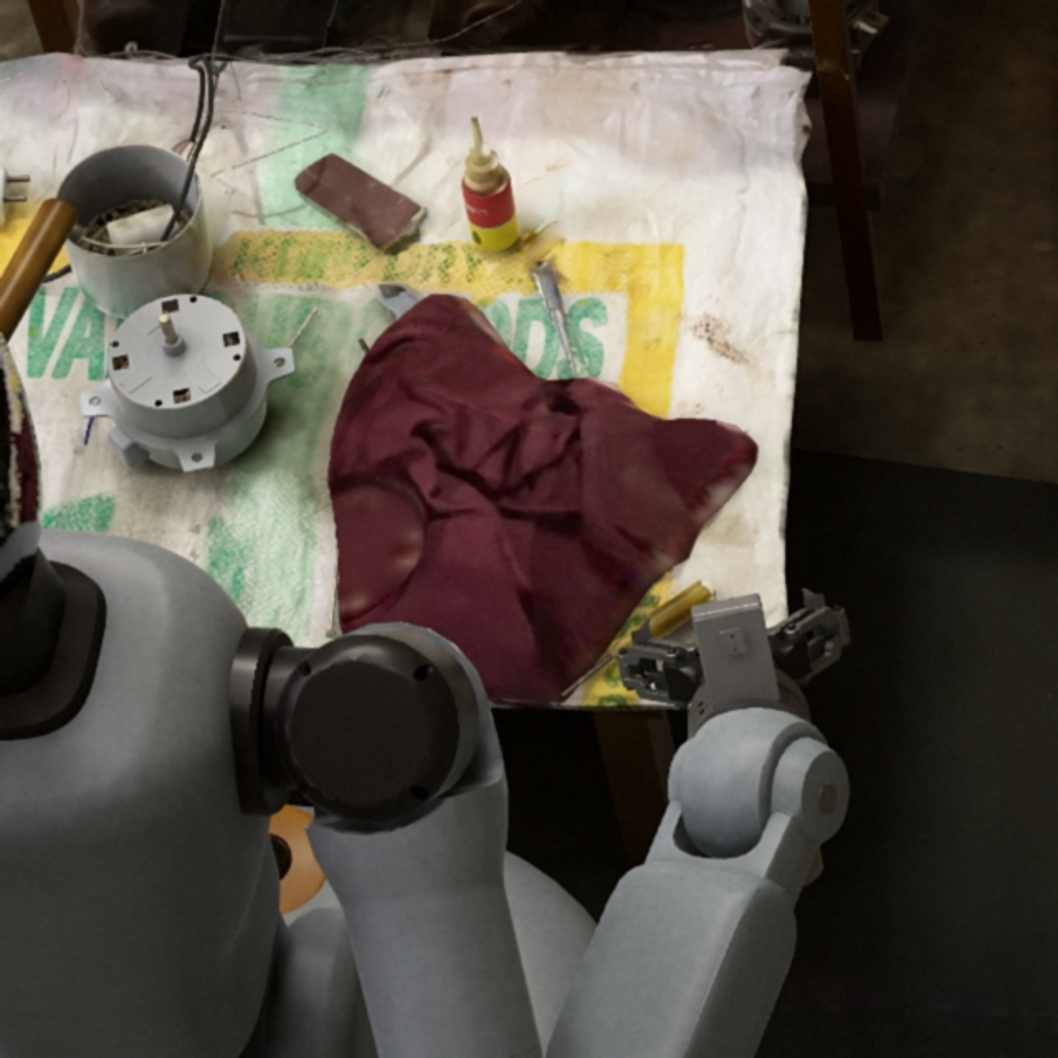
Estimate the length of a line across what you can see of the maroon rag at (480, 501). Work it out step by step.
Actual span ~ 25.9 cm
Endpoints: (334, 433), (653, 583)
Span in pixels = sqrt((653 - 334)**2 + (583 - 433)**2) = 353 px
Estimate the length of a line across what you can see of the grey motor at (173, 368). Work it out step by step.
Actual span ~ 10.1 cm
Endpoints: (114, 390), (249, 342)
Span in pixels = sqrt((249 - 114)**2 + (390 - 342)**2) = 143 px
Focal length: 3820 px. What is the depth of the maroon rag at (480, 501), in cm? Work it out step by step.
Distance from the camera = focal length * actual span / span in pixels = 3820 * 25.9 / 353 = 280.3 cm
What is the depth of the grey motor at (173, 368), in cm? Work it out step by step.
Distance from the camera = focal length * actual span / span in pixels = 3820 * 10.1 / 143 = 269.8 cm
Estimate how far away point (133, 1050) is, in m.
2.241
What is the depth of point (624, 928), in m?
2.174
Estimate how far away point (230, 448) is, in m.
2.736
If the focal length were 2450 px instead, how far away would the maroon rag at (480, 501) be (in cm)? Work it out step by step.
Distance from the camera = focal length * actual span / span in pixels = 2450 * 25.9 / 353 = 179.8 cm
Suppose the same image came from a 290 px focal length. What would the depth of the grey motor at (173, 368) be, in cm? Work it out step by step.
Distance from the camera = focal length * actual span / span in pixels = 290 * 10.1 / 143 = 20.5 cm
